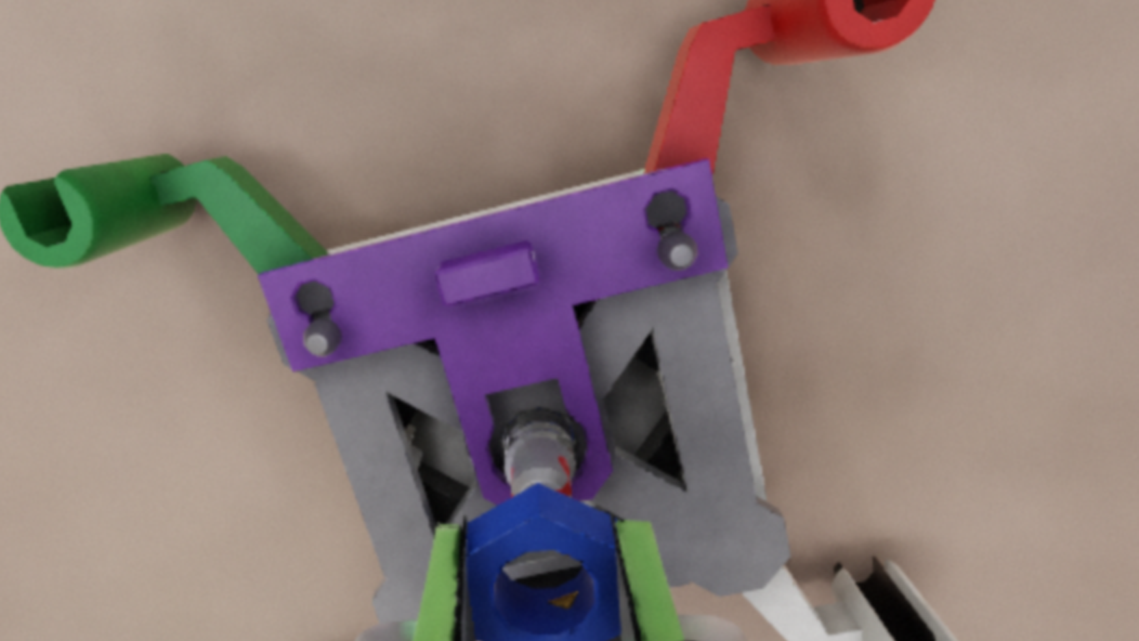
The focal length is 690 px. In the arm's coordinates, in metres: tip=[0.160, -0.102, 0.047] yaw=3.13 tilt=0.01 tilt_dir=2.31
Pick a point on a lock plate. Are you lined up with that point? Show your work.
Lock plate: pixel (596, 234)
Where the gripper would land: (539, 498)
Offset right in the picture ≈ 0.019 m
Offset up in the picture ≈ 0.062 m
Picture right, in the arm's axes = (cos(yaw), sin(yaw)) = (cos(3.13), sin(3.13)) = (-1.000, 0.012)
Picture up, in the arm's axes = (-sin(yaw), cos(yaw)) = (-0.012, -1.000)
Move = offset right × picture right + offset up × picture up = 0.019 × (-1.000, 0.012) + 0.062 × (-0.012, -1.000) = (-0.020, -0.062) m
New position = tip + move = (0.160, -0.102) + (-0.020, -0.062) = (0.140, -0.164) m
Distance to move = √((-0.020)² + (-0.062)²) = 0.065 m
Lined up (within 0.02 m)? 0.065 ≥ 0.02, so no
